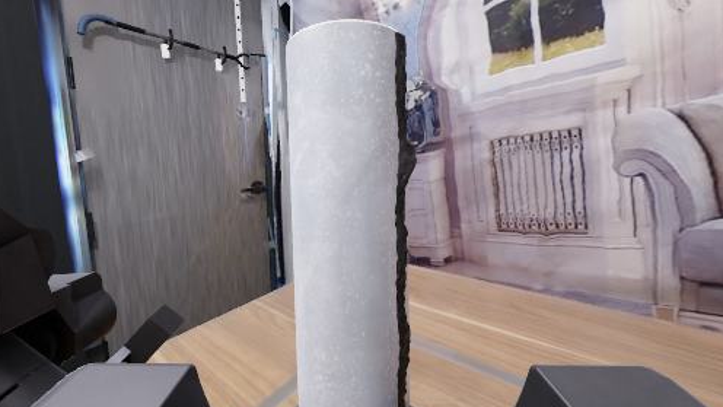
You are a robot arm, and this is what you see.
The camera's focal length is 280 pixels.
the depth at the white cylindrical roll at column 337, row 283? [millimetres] About 92 mm.
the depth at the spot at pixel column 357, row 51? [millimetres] About 85 mm.
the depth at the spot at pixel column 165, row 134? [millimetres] About 1342 mm.
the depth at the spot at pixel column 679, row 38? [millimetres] About 425 mm.
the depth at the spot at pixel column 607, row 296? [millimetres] About 530 mm.
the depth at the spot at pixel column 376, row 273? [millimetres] About 94 mm.
